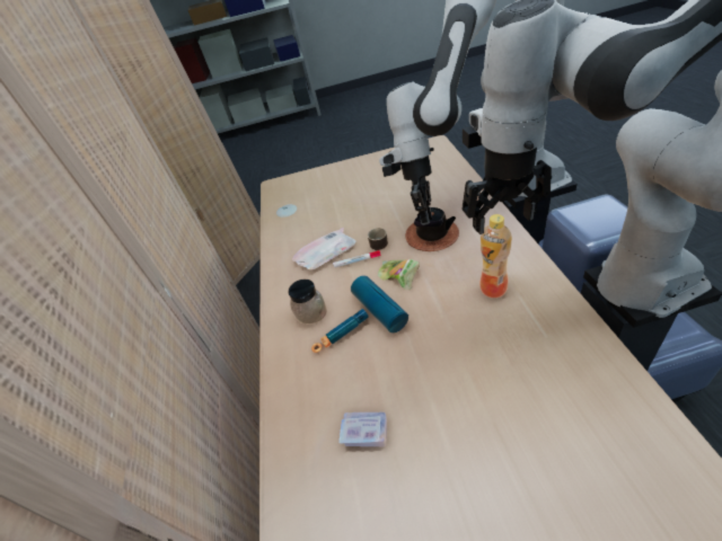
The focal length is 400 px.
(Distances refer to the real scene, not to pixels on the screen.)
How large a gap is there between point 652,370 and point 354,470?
0.981 meters

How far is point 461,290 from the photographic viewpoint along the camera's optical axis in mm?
1037

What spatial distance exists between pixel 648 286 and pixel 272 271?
954 millimetres

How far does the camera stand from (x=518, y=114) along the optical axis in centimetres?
54.3

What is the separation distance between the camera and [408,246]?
1.201 meters

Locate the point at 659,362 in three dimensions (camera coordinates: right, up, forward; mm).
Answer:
(891, -274, 1201)

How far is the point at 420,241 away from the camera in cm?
119.5

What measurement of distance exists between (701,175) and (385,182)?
3.227ft

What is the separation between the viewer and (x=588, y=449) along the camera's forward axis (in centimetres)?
71.3

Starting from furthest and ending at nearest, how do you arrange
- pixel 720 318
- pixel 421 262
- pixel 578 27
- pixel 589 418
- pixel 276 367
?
pixel 720 318, pixel 421 262, pixel 276 367, pixel 589 418, pixel 578 27

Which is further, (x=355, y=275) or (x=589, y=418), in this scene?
(x=355, y=275)

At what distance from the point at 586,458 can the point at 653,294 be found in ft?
1.243

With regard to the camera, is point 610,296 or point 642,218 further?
point 610,296

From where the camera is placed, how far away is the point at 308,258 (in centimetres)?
120.7

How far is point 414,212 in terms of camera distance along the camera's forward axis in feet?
4.329

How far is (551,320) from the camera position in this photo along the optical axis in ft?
3.024

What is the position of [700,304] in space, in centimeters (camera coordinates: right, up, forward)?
(73.8, -7.5, 87.6)

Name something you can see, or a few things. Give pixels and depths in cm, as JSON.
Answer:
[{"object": "black kettle", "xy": [442, 228], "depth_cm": 115.8}, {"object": "teal cylinder", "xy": [368, 296], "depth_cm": 100.0}, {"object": "glass jar", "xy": [300, 312], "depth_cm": 100.7}, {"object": "drink bottle", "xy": [494, 285], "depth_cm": 96.0}, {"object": "purple box", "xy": [352, 428], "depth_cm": 79.0}, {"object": "green snack bag", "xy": [397, 267], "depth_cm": 109.6}]
